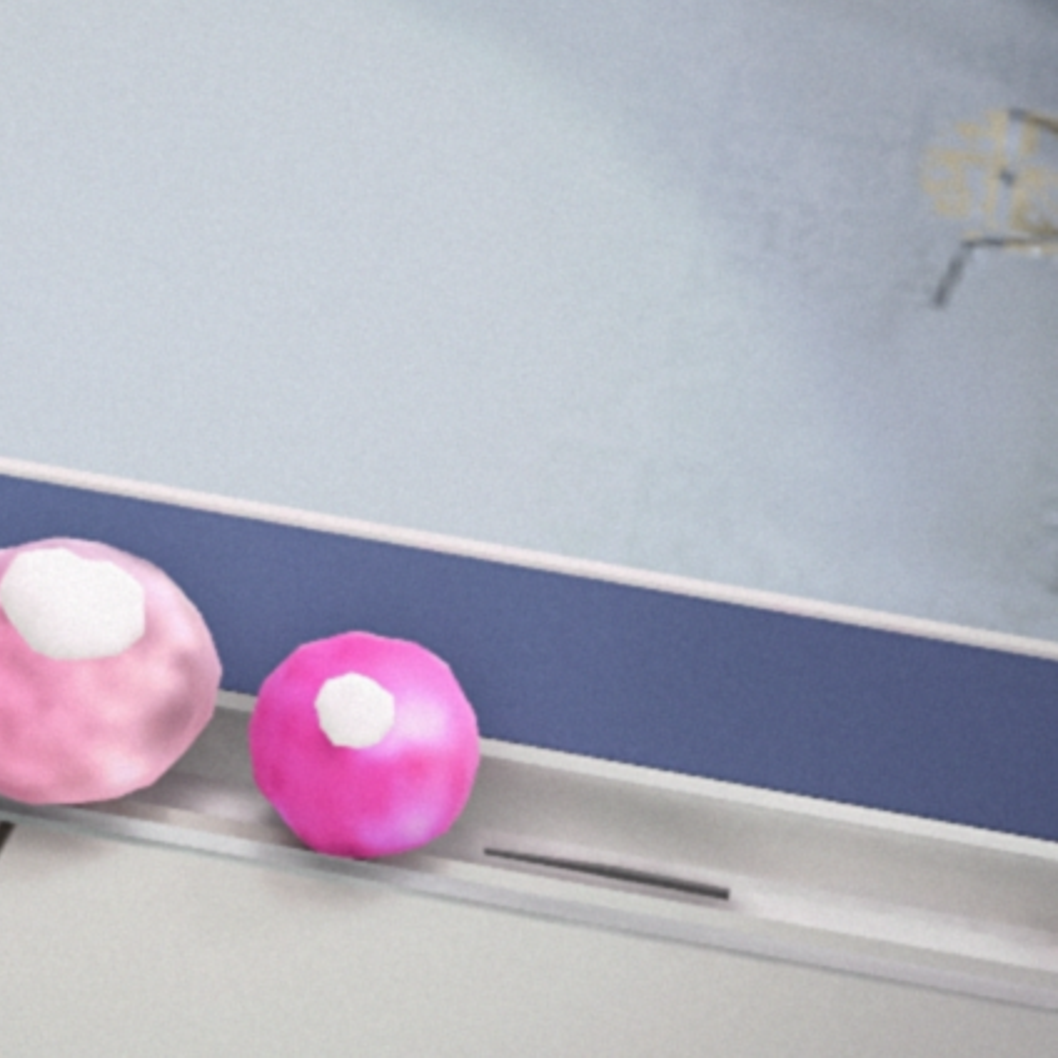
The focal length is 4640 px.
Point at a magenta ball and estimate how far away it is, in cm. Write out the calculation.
Position in the image: (375, 767)
Opposite edges: (249, 744), (478, 744)
Span in pixels = 478 - 249 = 229 px
Actual span ≈ 2.6 cm
Depth = focal length * actual span / span in pixels = 4640 * 2.6 / 229 = 52.7 cm
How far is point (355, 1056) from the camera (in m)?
0.51
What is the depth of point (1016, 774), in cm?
53.7
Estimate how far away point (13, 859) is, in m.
0.52
